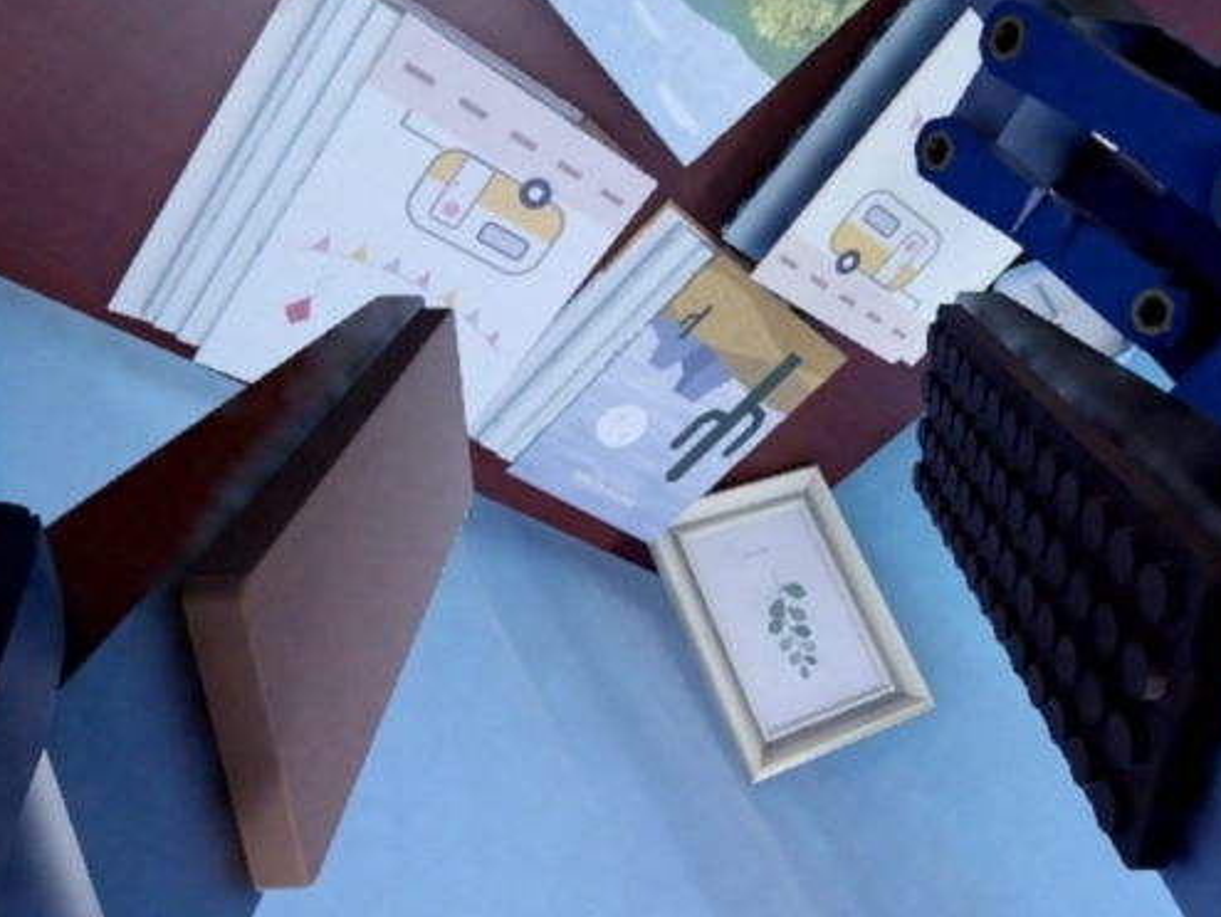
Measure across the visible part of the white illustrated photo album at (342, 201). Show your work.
Actual span: about 16.2 cm
Edge pixels: (210, 121), (545, 326)
Apparent span = sqrt((545 - 210)^2 + (326 - 121)^2) = 393 px
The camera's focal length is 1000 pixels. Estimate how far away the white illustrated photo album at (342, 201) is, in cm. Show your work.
Depth = focal length * actual span / apparent span = 1000 * 16.2 / 393 = 41.2 cm
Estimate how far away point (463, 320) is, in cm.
46.7
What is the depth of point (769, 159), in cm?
52.4
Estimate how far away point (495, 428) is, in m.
0.566
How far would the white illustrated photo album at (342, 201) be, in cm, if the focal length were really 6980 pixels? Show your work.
Depth = focal length * actual span / apparent span = 6980 * 16.2 / 393 = 287.7 cm
